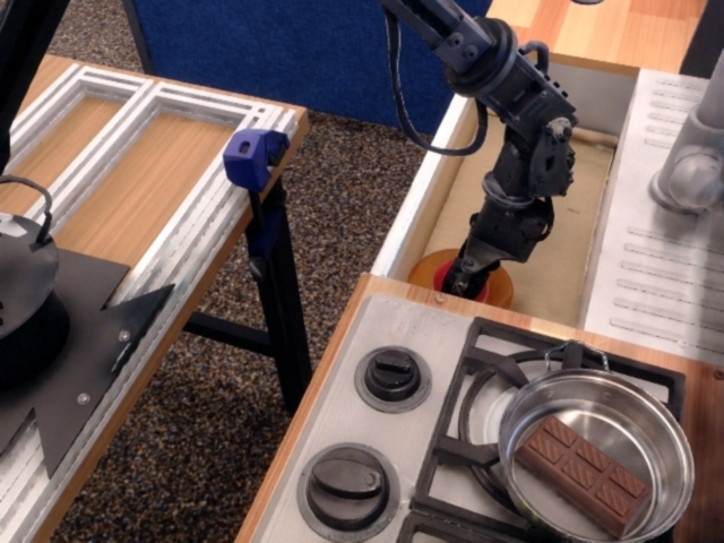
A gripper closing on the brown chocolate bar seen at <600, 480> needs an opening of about 32 millimetres.
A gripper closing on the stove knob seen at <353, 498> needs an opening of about 46 millimetres.
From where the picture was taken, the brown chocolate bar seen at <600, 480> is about 377 millimetres away.
